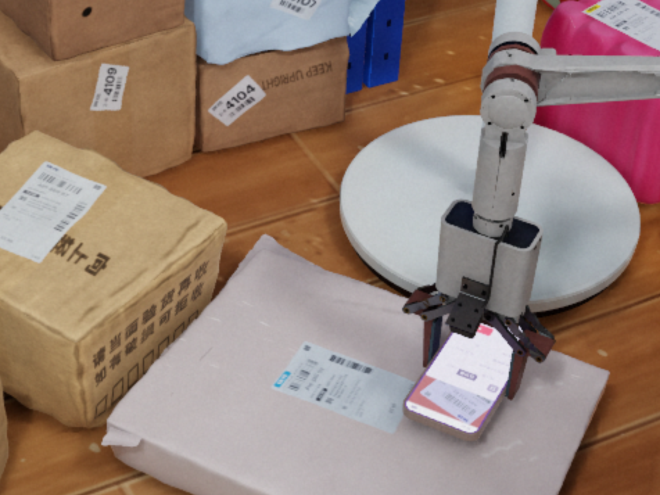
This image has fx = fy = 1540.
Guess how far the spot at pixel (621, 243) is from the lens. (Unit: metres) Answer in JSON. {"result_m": 1.73}
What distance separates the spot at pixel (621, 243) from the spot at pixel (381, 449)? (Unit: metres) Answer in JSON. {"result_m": 0.45}
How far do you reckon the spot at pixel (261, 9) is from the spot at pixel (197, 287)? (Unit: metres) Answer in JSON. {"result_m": 0.38}
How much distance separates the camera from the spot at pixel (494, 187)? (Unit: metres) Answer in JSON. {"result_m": 1.32}
